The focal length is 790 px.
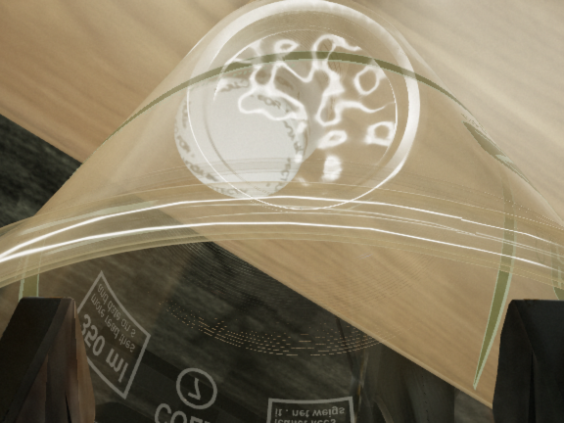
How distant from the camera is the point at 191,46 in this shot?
0.310 meters

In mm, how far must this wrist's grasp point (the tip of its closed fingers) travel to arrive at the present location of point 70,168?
1625

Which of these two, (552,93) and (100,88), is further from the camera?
(100,88)

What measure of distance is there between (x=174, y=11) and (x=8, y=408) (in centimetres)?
24.0

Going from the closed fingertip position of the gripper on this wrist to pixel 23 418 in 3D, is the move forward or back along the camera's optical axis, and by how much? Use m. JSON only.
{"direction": "back", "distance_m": 0.027}

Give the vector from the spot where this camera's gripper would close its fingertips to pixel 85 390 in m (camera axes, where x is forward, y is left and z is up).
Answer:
(-0.006, 0.028, -0.007)

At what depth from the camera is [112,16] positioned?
1.016ft

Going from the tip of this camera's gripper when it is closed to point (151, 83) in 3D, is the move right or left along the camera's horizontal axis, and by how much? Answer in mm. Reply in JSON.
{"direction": "left", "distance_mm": 55}

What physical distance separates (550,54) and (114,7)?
6.54 inches

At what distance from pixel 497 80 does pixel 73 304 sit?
8.88 inches

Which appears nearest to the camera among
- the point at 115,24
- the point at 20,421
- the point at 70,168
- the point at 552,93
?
the point at 20,421

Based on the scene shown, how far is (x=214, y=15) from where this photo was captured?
301 millimetres

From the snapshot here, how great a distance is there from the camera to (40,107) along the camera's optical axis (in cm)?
33.8

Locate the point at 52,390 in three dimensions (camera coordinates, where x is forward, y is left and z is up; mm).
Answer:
(93, 27, -21)

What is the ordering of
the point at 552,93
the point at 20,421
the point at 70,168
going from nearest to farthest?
the point at 20,421 → the point at 552,93 → the point at 70,168

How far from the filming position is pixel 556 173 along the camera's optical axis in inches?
12.05

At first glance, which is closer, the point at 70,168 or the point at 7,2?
the point at 7,2

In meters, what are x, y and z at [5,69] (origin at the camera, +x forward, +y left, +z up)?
(0.332, 0.116, 0.060)

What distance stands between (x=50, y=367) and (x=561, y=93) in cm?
24.4

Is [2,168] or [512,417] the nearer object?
[512,417]

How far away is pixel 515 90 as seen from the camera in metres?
0.292

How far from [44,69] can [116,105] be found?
3.3 centimetres

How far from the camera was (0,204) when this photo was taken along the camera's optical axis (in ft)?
5.767

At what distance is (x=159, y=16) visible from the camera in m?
0.306

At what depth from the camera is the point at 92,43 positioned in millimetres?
318

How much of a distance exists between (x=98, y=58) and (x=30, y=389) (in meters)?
0.251

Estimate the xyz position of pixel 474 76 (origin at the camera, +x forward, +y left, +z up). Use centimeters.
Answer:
(29.3, -7.2, 5.0)
